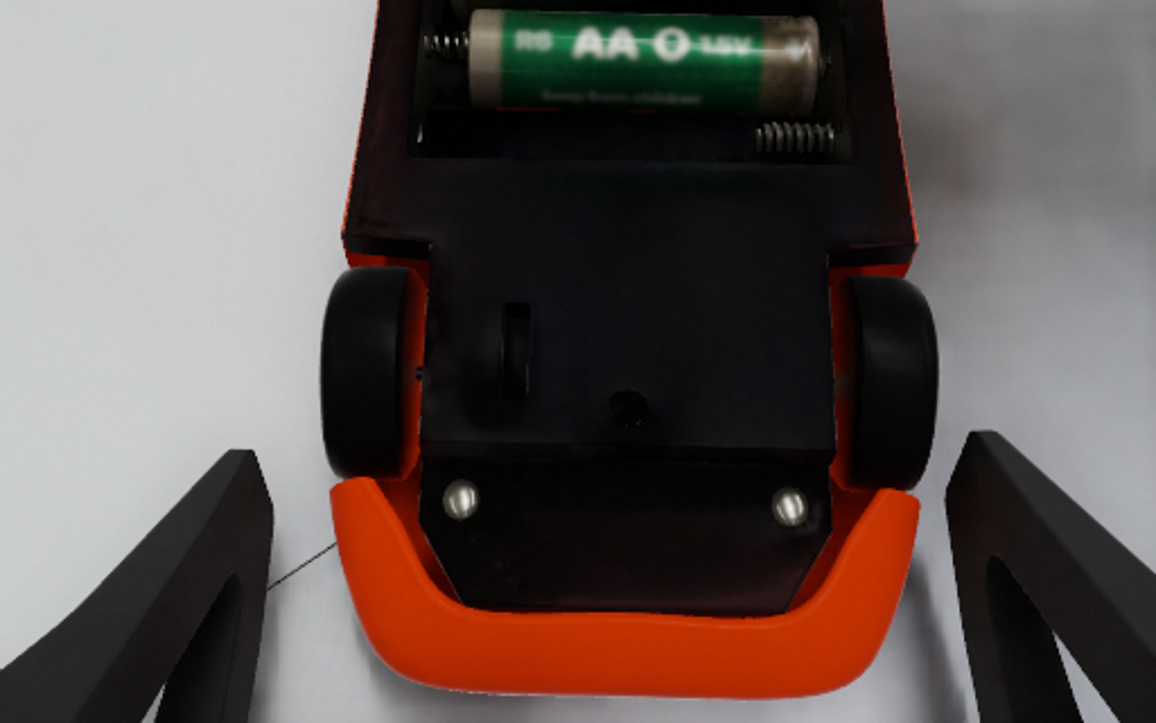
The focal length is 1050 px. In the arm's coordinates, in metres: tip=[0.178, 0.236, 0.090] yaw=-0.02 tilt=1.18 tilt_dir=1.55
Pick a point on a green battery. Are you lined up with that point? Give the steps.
Green battery: at (786, 50)
Going straight down, the gripper lands at: (608, 475)
Gap right in the picture ≈ 0.025 m
Gap up in the picture ≈ 0.057 m
Picture right, in the arm's axes = (cos(yaw), sin(yaw)) = (cos(-0.02), sin(-0.02)) = (1.000, -0.020)
Picture up, in the arm's axes = (-sin(yaw), cos(yaw)) = (0.020, 1.000)
Move = gap right × picture right + gap up × picture up = 0.025 × (1.000, -0.020) + 0.057 × (0.020, 1.000) = (0.026, 0.057) m
Target = tip + move = (0.178, 0.236) + (0.026, 0.057) = (0.204, 0.293) m
Distance to move = √(0.026² + 0.057²) = 0.063 m
Lined up (within 0.02 m)? 0.063 ≥ 0.02, so no
